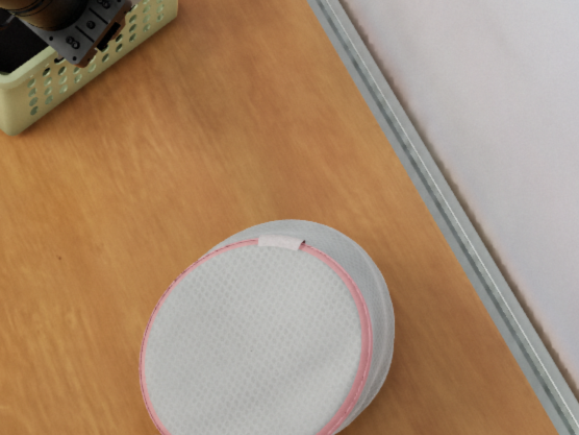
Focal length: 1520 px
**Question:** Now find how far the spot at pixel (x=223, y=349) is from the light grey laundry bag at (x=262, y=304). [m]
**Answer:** 0.041 metres

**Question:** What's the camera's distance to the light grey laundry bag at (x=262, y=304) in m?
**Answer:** 1.022 metres

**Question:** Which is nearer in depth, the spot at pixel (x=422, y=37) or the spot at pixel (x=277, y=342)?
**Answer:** the spot at pixel (x=277, y=342)

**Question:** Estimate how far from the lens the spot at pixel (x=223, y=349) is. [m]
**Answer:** 1.021 metres

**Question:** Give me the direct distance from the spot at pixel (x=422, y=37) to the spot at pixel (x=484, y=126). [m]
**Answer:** 0.106 metres

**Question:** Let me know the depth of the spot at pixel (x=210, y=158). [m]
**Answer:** 1.241 metres

